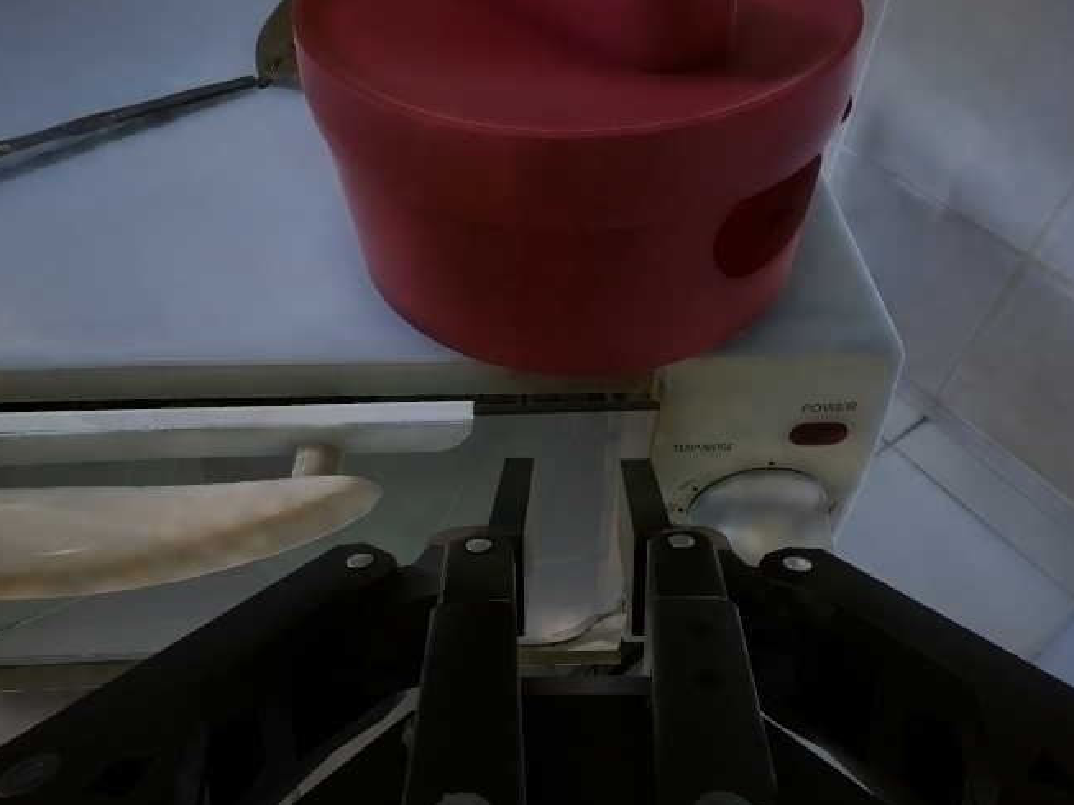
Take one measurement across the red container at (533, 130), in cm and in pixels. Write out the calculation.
Real size ≈ 10.0 cm
Endpoints: (307, 102), (821, 166)
Apparent size = √((821 - 307)² + (166 - 102)²) = 518 px
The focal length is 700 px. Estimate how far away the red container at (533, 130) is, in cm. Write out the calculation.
Distance from the camera = focal length × real size / apparent size = 700 × 10.0 / 518 = 13.5 cm
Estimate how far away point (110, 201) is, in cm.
19.8
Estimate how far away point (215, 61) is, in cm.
25.2
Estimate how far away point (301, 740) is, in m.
0.106
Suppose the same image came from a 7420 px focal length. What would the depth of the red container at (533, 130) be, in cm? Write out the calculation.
Distance from the camera = focal length × real size / apparent size = 7420 × 10.0 / 518 = 143.2 cm
